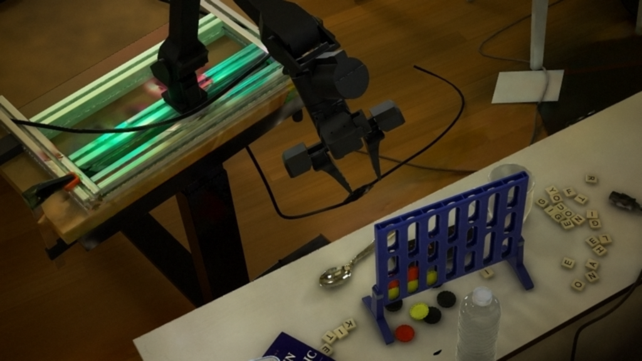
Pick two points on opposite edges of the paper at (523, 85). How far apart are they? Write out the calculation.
Physical span ≈ 14.4 cm
Opposite edges: (495, 87), (544, 85)
Apparent span = √((544 - 495)² + (87 - 85)²) = 49 px
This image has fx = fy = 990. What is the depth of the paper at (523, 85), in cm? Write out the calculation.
Distance from the camera = focal length × physical span / apparent span = 990 × 14.4 / 49 = 290.9 cm
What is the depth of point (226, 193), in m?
1.989
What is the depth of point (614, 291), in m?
1.685
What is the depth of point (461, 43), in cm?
308.8
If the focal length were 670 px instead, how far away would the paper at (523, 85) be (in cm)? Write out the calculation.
Distance from the camera = focal length × physical span / apparent span = 670 × 14.4 / 49 = 196.9 cm
